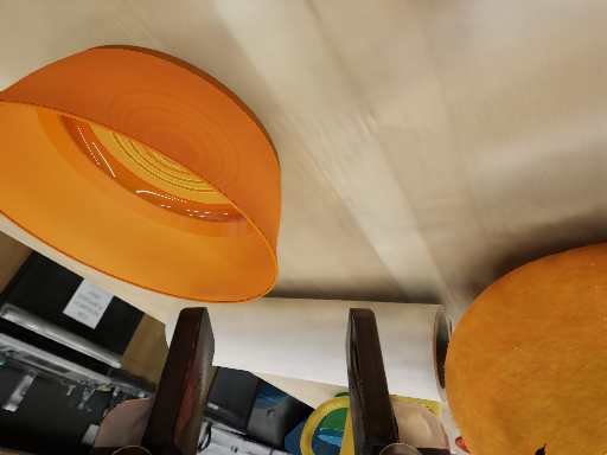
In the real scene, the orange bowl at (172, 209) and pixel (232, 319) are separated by 10 centimetres, point to point.
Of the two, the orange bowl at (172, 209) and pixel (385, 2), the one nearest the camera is pixel (385, 2).
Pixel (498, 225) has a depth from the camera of 16 centimetres.
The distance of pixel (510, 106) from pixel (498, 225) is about 6 centimetres.
